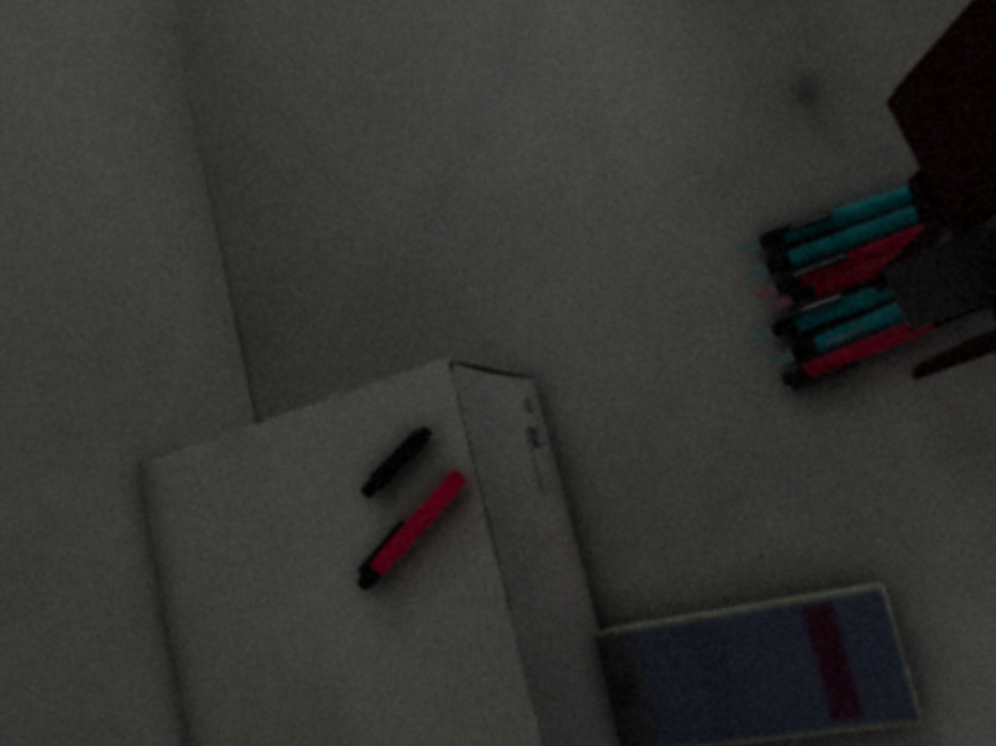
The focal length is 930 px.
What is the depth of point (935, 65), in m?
0.348
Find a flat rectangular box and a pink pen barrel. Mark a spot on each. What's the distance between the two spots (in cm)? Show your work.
Flat rectangular box: pixel (703, 703), depth ≈ 50.5 cm
Pink pen barrel: pixel (388, 556), depth ≈ 46.6 cm
Gap across the image ≈ 18.9 cm
Depth gap = 50.5 - 46.6 = 3.9 cm
Total distance = √(gap across the image² + depth gap²) = √(18.9² + 3.9²) = 19.3 cm
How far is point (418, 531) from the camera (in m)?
0.462
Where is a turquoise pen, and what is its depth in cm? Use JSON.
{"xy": [781, 232], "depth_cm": 51.1}
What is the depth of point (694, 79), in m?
0.551
